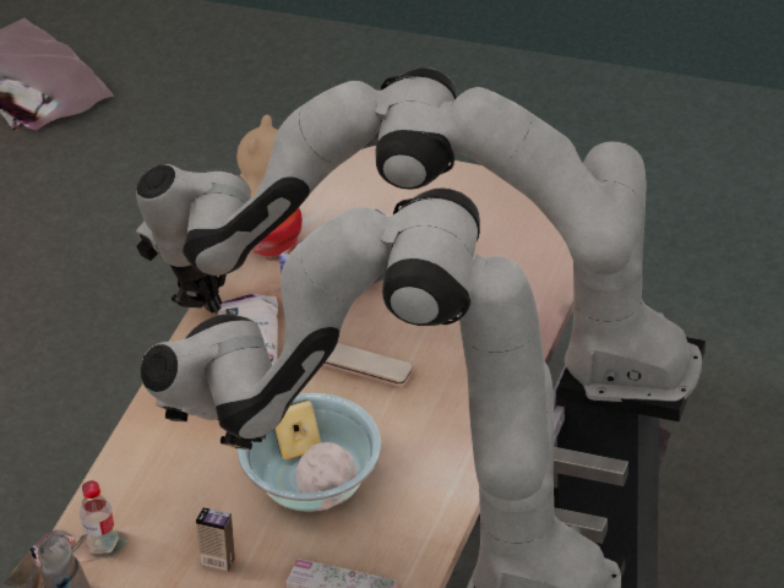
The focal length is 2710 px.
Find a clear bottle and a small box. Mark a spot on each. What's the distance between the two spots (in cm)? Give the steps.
Clear bottle: pixel (98, 524), depth: about 418.5 cm
Small box: pixel (212, 521), depth: about 414.0 cm
Offset in the image plane: about 17.9 cm
Depth offset = 418.5 - 414.0 = 4.5 cm
Distance = sqrt(offset in the image plane^2 + depth offset^2) = sqrt(17.9^2 + 4.5^2) = 18.5 cm
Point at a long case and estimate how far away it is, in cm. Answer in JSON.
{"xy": [342, 358], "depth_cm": 450.9}
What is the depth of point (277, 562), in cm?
420.1
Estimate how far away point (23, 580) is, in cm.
417.5
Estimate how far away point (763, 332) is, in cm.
560.7
